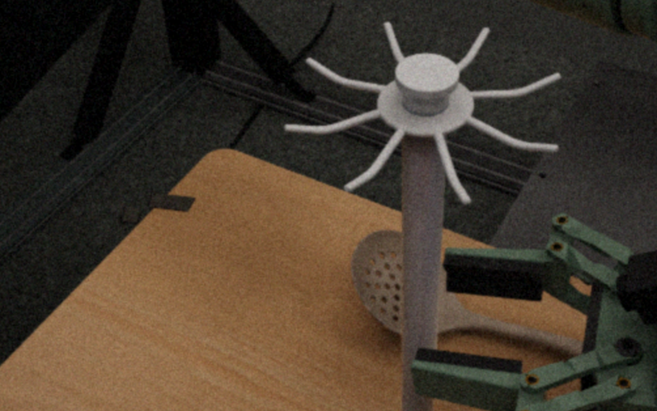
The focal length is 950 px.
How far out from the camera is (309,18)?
2.243 m

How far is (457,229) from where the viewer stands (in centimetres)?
174.5

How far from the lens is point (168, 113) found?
199.7cm

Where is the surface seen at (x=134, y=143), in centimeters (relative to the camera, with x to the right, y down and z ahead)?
(-39.9, -12.8, 192.9)

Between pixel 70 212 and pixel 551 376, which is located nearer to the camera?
pixel 551 376

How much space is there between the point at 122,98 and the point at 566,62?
3.198 feet

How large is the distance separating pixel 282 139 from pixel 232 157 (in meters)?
0.956

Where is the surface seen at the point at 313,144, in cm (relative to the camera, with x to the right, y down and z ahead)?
(-3.1, -12.4, 192.2)

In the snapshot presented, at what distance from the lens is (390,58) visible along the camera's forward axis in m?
2.124

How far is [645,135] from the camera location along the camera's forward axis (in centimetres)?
135.5

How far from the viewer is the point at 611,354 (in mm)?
426

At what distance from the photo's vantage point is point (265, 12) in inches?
89.29

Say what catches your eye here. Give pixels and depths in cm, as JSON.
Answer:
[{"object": "white utensil stand", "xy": [405, 104], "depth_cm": 38.2}, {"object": "brown slotted skimmer spoon", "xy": [390, 241], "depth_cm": 83.9}]

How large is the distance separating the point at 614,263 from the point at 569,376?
2.636ft

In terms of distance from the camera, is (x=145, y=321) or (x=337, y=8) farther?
(x=337, y=8)

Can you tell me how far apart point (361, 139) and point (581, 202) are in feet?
2.367

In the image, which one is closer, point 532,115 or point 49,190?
point 49,190

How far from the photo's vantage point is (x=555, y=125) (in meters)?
1.948
